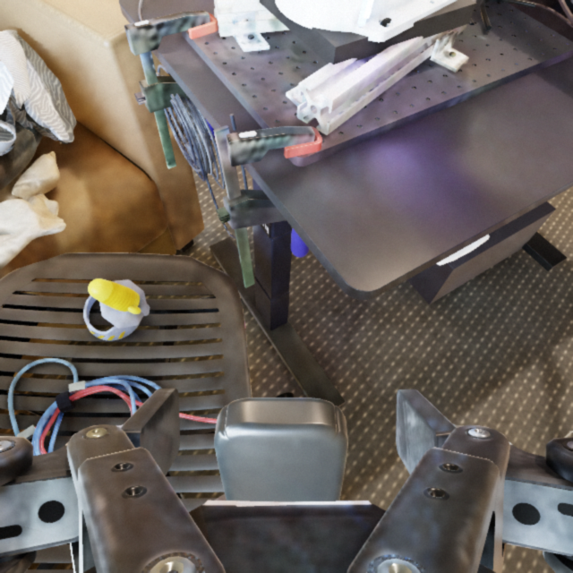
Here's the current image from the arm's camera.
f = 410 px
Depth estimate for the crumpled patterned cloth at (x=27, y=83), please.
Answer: 708 mm
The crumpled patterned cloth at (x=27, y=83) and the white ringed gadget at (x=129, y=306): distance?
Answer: 456 mm
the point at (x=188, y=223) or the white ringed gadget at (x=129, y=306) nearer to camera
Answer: the white ringed gadget at (x=129, y=306)
